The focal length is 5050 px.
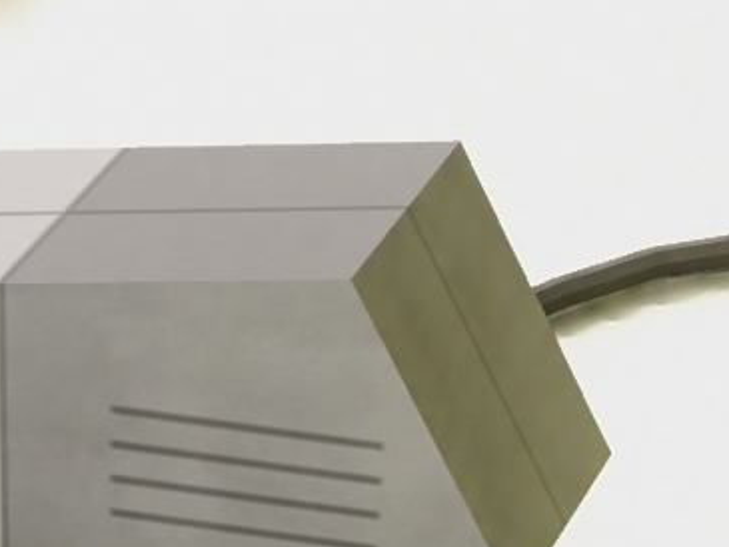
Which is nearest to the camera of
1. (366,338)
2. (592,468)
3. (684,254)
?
(366,338)

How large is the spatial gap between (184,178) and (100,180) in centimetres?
1.0

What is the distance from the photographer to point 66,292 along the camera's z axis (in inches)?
22.56

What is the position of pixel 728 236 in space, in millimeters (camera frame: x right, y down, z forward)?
(49, -5, 681)

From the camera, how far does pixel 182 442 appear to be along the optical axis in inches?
23.16

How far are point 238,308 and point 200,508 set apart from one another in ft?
0.115

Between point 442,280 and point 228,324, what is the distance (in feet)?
0.099

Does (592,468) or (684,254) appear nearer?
(592,468)

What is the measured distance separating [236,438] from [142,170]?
0.037 m

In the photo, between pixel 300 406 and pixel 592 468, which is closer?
pixel 300 406

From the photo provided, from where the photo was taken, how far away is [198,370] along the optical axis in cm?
57.9

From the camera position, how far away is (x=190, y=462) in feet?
1.937

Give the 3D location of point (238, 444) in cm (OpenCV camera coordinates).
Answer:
(-1.5, 2.0, 58.7)

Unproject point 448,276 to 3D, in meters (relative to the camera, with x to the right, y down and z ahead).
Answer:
(0.010, 0.000, 0.591)

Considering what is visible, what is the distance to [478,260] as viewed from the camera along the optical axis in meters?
0.601

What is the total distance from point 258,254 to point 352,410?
2.2 cm

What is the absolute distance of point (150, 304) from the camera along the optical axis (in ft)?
1.878

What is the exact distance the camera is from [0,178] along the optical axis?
1.980 ft

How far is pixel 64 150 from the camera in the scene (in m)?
0.610

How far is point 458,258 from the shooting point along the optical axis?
595 mm

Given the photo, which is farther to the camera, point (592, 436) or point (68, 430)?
point (592, 436)

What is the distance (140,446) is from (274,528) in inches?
0.77

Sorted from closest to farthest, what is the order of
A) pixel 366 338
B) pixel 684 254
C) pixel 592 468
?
1. pixel 366 338
2. pixel 592 468
3. pixel 684 254
